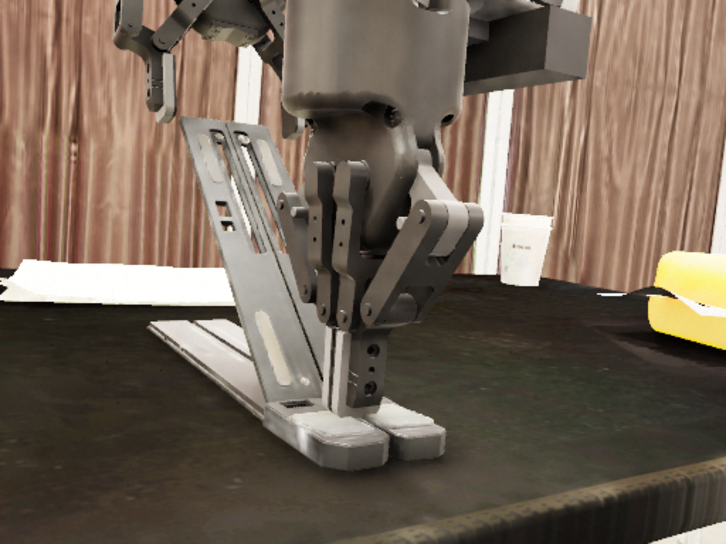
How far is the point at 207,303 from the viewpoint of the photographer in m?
0.611

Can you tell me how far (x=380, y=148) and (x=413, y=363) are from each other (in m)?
0.224

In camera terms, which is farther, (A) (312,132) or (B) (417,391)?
(B) (417,391)

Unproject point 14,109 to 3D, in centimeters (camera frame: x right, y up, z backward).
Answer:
(-54.4, 25.4, -106.8)

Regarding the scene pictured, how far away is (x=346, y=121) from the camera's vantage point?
278 millimetres

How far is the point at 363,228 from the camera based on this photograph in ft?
0.887

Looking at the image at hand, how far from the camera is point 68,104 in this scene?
111.8 centimetres

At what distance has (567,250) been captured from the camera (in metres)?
1.331

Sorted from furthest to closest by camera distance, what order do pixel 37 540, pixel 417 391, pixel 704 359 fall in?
pixel 704 359 > pixel 417 391 > pixel 37 540

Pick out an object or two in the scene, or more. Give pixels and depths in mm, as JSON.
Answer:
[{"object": "white paper cup", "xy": [519, 258], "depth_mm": 978}, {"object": "yellow tissue pack", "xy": [695, 278], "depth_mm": 611}]

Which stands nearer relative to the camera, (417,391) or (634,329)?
(417,391)

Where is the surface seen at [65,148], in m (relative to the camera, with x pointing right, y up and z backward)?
(-0.487, 0.203, -1.120)

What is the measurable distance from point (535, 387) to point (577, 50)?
21.0cm

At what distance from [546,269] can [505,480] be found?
1.108 meters

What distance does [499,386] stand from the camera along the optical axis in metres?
0.413

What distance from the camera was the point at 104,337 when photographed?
45.9 cm

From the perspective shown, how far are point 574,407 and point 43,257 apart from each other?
3.198 feet

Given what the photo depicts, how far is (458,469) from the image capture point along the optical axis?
276 millimetres
